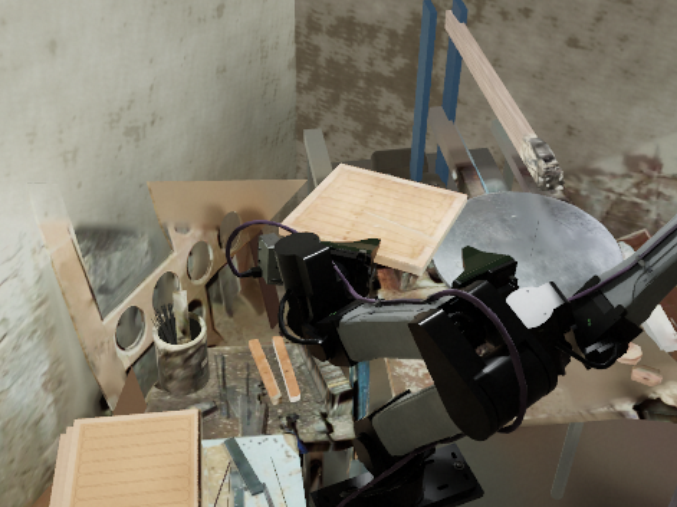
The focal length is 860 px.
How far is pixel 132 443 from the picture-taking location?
145.1 cm

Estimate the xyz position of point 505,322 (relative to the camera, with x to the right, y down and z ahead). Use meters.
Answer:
(0.156, 0.065, 0.807)

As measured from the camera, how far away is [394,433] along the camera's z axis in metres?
0.967

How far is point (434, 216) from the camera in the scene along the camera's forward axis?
1286mm

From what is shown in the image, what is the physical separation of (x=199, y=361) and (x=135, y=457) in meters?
0.312

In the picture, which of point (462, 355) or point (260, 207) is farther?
point (260, 207)

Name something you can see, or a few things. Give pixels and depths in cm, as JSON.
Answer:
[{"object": "wooden board", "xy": [362, 207], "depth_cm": 129.4}]

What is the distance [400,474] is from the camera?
3.390ft

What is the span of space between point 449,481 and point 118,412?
1.101m

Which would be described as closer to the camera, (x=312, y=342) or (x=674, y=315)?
(x=312, y=342)

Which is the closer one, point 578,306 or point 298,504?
point 578,306

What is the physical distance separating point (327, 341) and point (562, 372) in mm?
289

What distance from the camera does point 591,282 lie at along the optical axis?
1.035 meters

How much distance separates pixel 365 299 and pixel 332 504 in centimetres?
28.6

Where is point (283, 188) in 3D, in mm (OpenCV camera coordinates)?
(-167, -198, 2619)

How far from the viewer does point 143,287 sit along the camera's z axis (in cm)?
202.3

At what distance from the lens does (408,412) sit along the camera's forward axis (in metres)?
0.926

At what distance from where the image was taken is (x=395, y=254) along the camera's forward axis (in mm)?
1184
